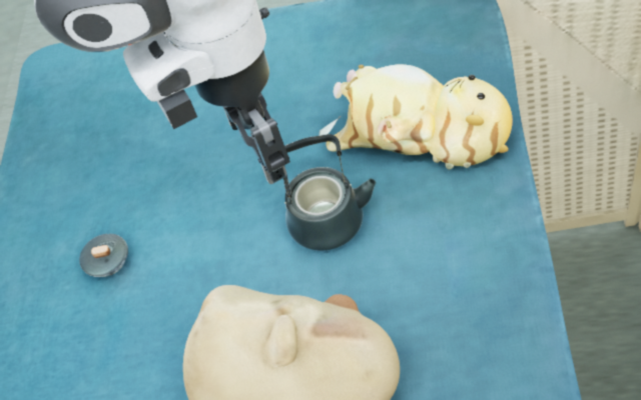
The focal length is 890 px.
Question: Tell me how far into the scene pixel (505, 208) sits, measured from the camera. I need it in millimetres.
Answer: 1076

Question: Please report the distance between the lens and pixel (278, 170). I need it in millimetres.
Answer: 926

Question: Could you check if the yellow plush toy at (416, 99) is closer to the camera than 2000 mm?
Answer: yes

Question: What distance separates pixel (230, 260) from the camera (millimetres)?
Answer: 1098

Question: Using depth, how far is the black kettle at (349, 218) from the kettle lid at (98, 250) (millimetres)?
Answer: 316

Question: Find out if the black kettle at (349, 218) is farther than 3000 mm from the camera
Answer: no

